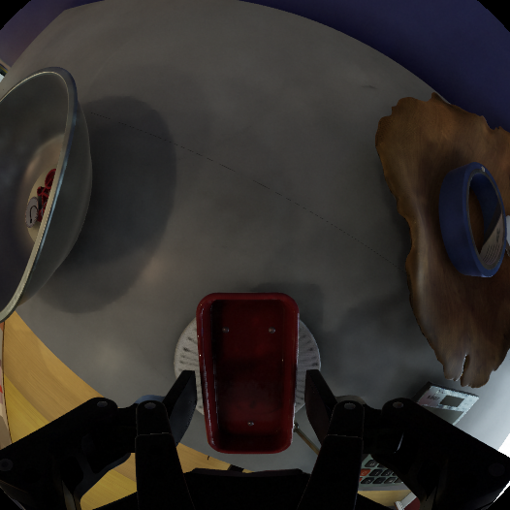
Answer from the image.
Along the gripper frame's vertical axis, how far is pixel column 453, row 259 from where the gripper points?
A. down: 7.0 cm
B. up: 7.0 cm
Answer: B
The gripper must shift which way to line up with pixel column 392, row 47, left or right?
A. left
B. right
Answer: B
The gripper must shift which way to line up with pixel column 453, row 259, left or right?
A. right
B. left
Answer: A
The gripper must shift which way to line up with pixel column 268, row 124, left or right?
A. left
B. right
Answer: B
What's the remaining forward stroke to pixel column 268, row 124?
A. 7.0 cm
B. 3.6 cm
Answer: B
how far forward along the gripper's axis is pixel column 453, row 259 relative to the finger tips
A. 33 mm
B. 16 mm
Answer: B
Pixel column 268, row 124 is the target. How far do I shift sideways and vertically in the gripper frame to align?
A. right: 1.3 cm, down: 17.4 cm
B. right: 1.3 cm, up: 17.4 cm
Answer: B
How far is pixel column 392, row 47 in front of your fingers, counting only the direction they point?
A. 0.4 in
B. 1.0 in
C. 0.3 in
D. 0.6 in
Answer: B
